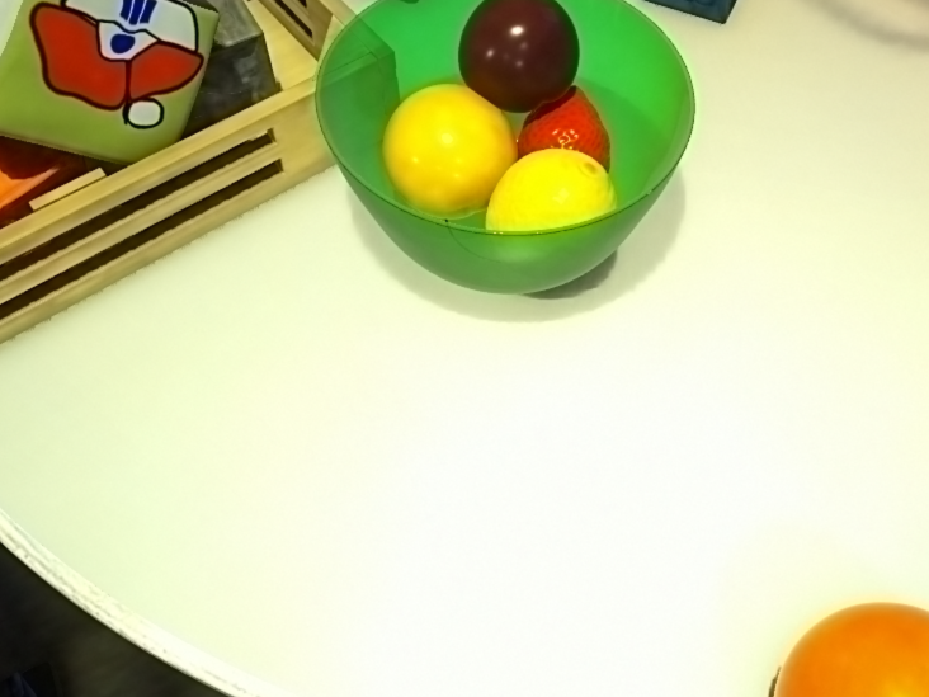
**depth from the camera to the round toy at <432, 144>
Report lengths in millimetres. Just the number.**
435

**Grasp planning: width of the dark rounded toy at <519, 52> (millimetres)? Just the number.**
53

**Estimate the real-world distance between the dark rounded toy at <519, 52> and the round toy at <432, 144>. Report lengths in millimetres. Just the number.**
53

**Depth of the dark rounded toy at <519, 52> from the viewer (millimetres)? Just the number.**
434

